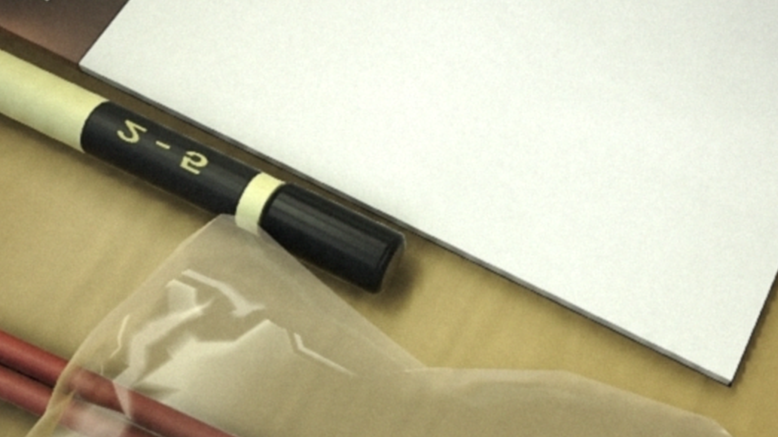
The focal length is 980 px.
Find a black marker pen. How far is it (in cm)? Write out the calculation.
Location: (330, 243)
Edge pixels: (175, 196), (200, 142)
Apparent span = sqrt((200 - 175)^2 + (196 - 142)^2) = 60 px
Physical span ≈ 1.6 cm
Distance = focal length * physical span / apparent span = 980 * 1.6 / 60 = 26.1 cm
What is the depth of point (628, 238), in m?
0.28
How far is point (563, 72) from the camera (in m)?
0.30
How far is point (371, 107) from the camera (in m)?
0.29
